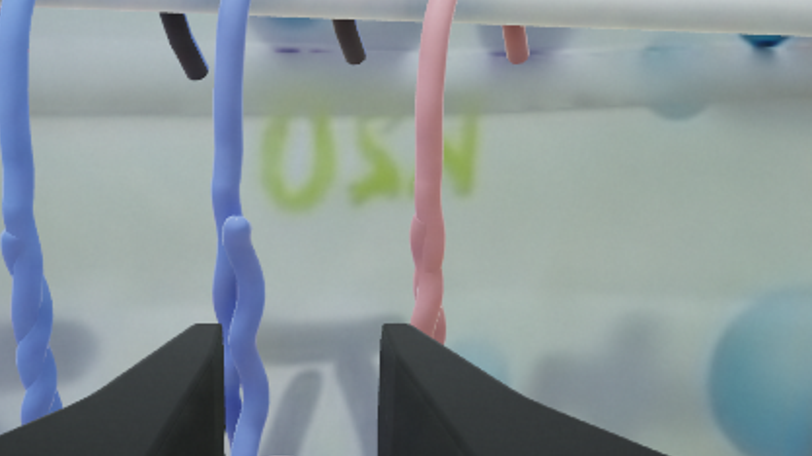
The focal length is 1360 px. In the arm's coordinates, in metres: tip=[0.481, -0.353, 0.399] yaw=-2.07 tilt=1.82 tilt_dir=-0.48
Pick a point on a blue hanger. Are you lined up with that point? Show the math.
Blue hanger: at (230, 301)
Spot straight below the gripper: below the image
Error right in the image ≈ -0.010 m
Error up in the image ≈ 0.070 m
Image right, in the arm's axes = (cos(yaw), sin(yaw)) = (cos(-2.07), sin(-2.07)) = (-0.479, -0.878)
Image up, in the arm's axes = (-sin(yaw), cos(yaw)) = (0.878, -0.479)
Move = error right · image right + error up · image up = -0.010 · (-0.479, -0.878) + 0.070 · (0.878, -0.479) = (0.066, -0.025) m
Target = tip + move = (0.481, -0.353) + (0.066, -0.025) = (0.547, -0.378) m
Distance to move = √(0.066² + (-0.025)²) = 0.071 m
Lined up (within 0.02 m)? 0.071 ≥ 0.02, so no
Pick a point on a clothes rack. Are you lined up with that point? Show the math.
Clothes rack: at (809, 0)
Spot straight below the gripper: below the image
Error right in the image ≈ 0.091 m
Error up in the image ≈ 0.122 m
Image right, in the arm's axes = (cos(yaw), sin(yaw)) = (cos(-2.07), sin(-2.07)) = (-0.479, -0.878)
Image up, in the arm's axes = (-sin(yaw), cos(yaw)) = (0.878, -0.479)
Move = error right · image right + error up · image up = 0.091 · (-0.479, -0.878) + 0.122 · (0.878, -0.479) = (0.064, -0.138) m
Target = tip + move = (0.481, -0.353) + (0.064, -0.138) = (0.545, -0.491) m
Distance to move = √(0.064² + (-0.138)²) = 0.152 m
Lined up (within 0.02 m)? 0.152 ≥ 0.02, so no
